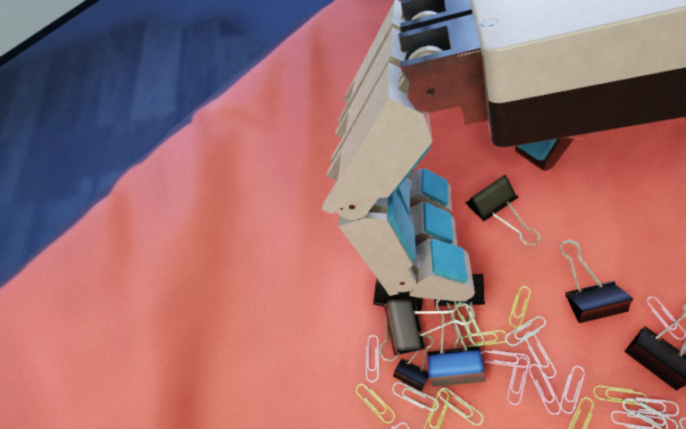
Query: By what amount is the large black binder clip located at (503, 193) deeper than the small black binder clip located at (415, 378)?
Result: Around 0.051 m, I think.
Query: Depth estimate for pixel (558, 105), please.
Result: About 0.151 m from the camera.
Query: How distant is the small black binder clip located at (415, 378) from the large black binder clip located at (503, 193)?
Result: 0.136 m
